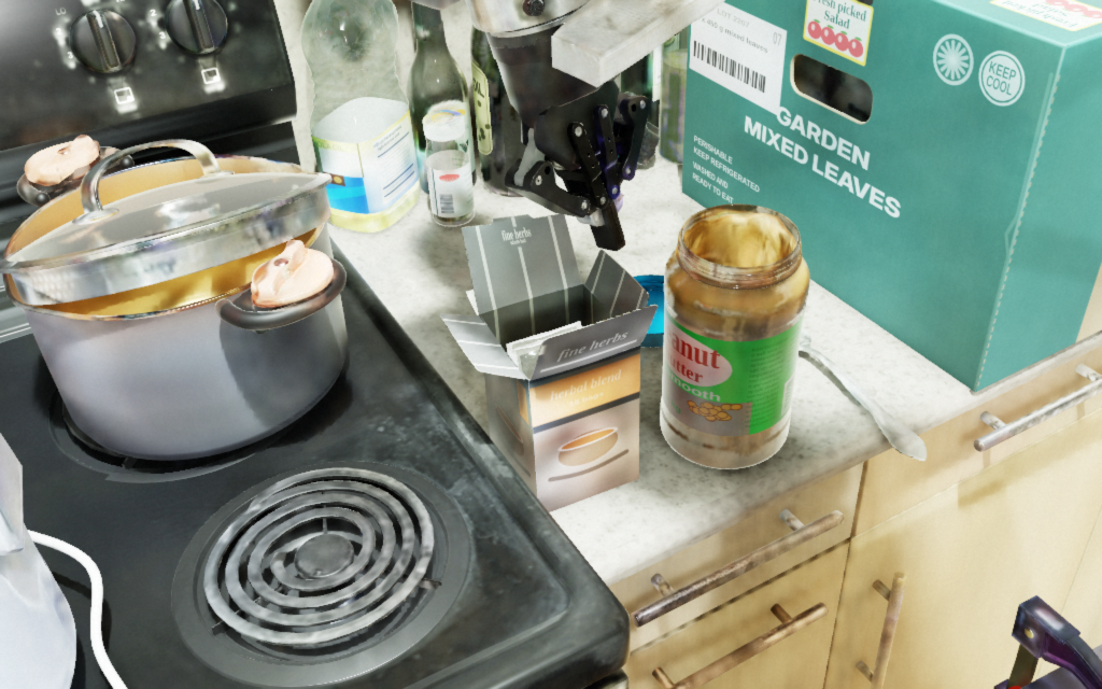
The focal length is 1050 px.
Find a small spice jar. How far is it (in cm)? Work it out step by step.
Location: (451, 197)
Edge pixels: (428, 183), (472, 178)
Size in the image = √((472 - 428)² + (183 - 178)²) = 44 px
Physical size ≈ 4.6 cm
Depth = focal length · physical size / size in the image = 1050 · 4.6 / 44 = 109.8 cm
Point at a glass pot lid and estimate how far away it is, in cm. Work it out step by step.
Location: (250, 209)
Edge pixels: (30, 243), (315, 172)
Size in the image = √((315 - 30)² + (243 - 172)²) = 294 px
Physical size ≈ 19.3 cm
Depth = focal length · physical size / size in the image = 1050 · 19.3 / 294 = 68.9 cm
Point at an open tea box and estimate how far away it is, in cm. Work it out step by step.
Location: (532, 420)
Edge pixels: (509, 216), (620, 485)
Size in the image = √((620 - 509)² + (485 - 216)²) = 291 px
Physical size ≈ 21.6 cm
Depth = focal length · physical size / size in the image = 1050 · 21.6 / 291 = 77.9 cm
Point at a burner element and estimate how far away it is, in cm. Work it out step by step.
Location: (322, 560)
Edge pixels: (204, 579), (433, 534)
Size in the image = √((433 - 204)² + (579 - 534)²) = 233 px
Physical size ≈ 14.6 cm
Depth = focal length · physical size / size in the image = 1050 · 14.6 / 233 = 65.8 cm
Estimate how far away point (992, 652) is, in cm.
127.9
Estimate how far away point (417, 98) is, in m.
1.091
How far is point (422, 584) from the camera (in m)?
0.664
